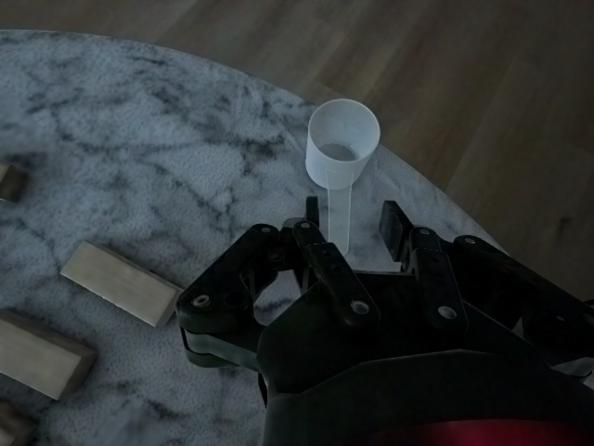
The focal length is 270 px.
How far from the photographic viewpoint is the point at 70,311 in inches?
7.35

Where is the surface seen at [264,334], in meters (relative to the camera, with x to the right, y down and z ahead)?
(-0.010, 0.033, 0.079)

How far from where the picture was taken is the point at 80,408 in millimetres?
172

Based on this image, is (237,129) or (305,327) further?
(237,129)

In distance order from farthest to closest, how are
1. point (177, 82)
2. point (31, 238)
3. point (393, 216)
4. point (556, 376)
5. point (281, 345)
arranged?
1. point (177, 82)
2. point (31, 238)
3. point (393, 216)
4. point (281, 345)
5. point (556, 376)

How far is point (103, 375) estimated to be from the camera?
177mm

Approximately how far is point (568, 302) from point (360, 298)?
0.07m

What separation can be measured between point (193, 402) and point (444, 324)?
16.9cm

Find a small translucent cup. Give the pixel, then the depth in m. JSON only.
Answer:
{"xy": [342, 170], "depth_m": 0.178}

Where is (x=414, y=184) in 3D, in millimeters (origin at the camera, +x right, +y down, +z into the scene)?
(94, -31, 217)

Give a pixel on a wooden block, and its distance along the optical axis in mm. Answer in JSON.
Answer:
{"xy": [61, 370], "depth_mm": 163}

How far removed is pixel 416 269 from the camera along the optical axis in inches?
3.98

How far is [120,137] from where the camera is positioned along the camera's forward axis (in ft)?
0.73

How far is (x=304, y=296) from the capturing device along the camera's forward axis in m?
0.09

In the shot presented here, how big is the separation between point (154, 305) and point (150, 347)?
0.104 ft

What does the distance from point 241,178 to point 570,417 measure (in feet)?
0.67

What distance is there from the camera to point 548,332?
0.271 ft

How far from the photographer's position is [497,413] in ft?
0.12

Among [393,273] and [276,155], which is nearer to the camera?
[393,273]
